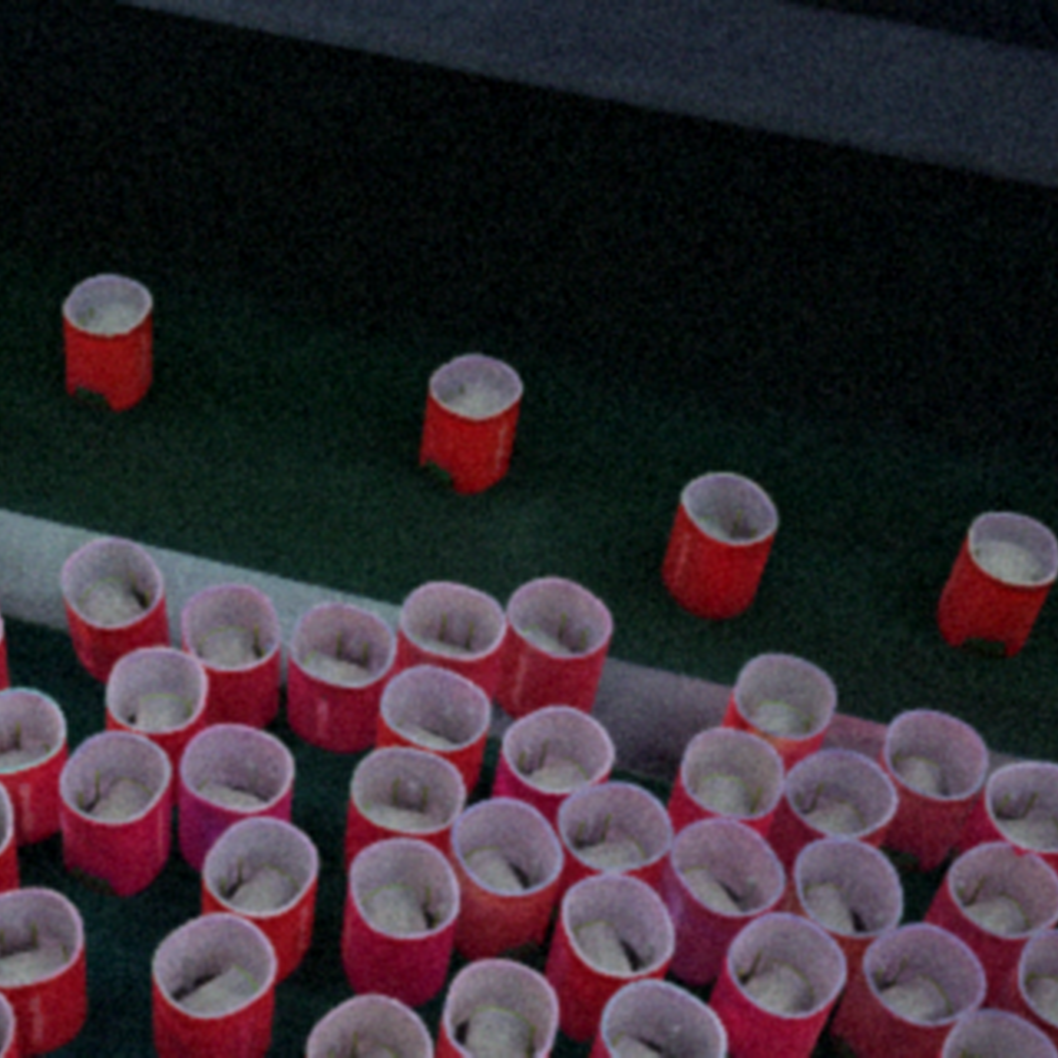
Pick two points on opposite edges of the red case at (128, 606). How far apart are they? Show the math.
Actual size ≈ 2.8 cm
Endpoints: (69, 618), (164, 599)
Size in pixels = √((164 - 69)² + (618 - 599)²) = 97 px
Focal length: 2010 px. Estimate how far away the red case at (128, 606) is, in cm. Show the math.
Depth = focal length × actual size / size in pixels = 2010 × 2.8 / 97 = 58.0 cm
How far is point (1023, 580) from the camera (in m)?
0.621
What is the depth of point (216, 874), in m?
0.529
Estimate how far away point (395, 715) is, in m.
0.574
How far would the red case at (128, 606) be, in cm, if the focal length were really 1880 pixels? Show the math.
Depth = focal length × actual size / size in pixels = 1880 × 2.8 / 97 = 54.3 cm
